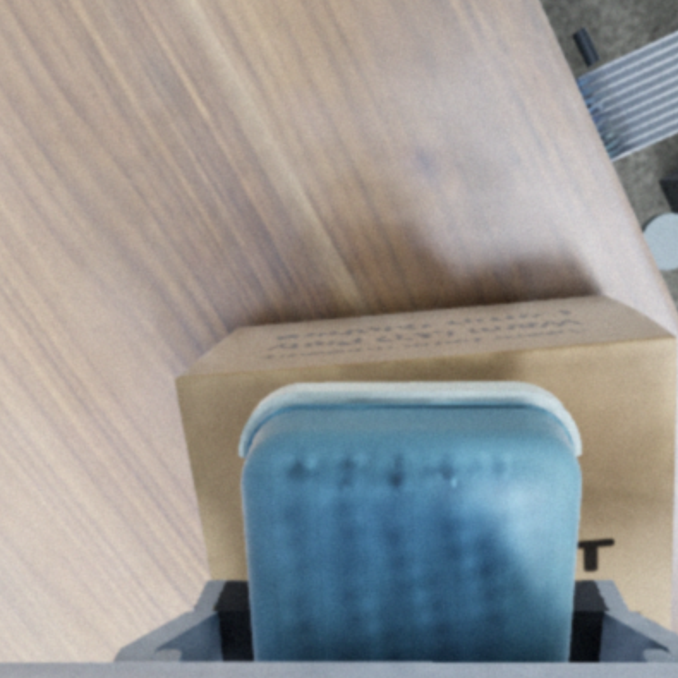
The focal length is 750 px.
A string stretched from the spot at pixel column 575, row 622 to the spot at pixel column 74, row 236 would measure 9.5 inches.
The spot at pixel column 344, row 72 is at a depth of 11.5 inches.
Seen from the camera, of the spot at pixel column 663, row 297 and the spot at pixel column 575, row 622 the further one is the spot at pixel column 663, row 297.
